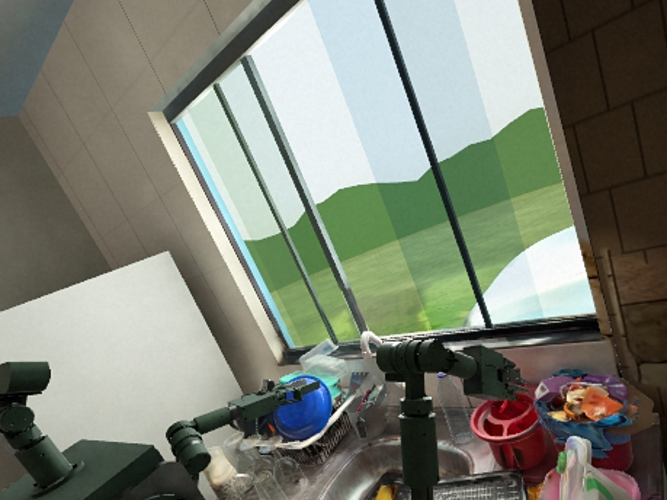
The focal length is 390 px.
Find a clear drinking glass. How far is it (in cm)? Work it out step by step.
Location: (288, 470)
Opposite edges: (269, 439), (297, 492)
Size in the image = √((297 - 269)² + (492 - 439)²) = 60 px
Actual size ≈ 17.6 cm
Distance = focal length · actual size / size in the image = 390 · 17.6 / 60 = 114.4 cm
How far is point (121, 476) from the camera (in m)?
0.557
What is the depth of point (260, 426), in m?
1.259
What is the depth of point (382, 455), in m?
1.253
